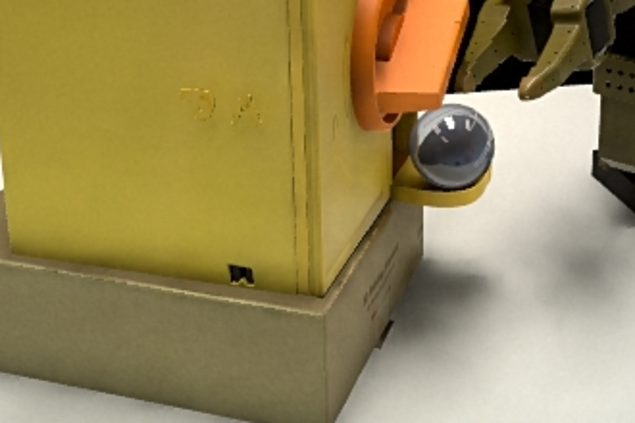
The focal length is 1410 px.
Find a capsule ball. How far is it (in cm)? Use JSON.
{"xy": [441, 147], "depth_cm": 80.0}
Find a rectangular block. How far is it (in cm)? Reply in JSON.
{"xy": [41, 327], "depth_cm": 77.0}
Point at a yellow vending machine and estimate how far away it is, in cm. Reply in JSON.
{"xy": [260, 97], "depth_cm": 68.5}
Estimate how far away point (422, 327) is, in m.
0.824
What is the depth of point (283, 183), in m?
0.696
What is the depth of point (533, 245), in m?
0.919
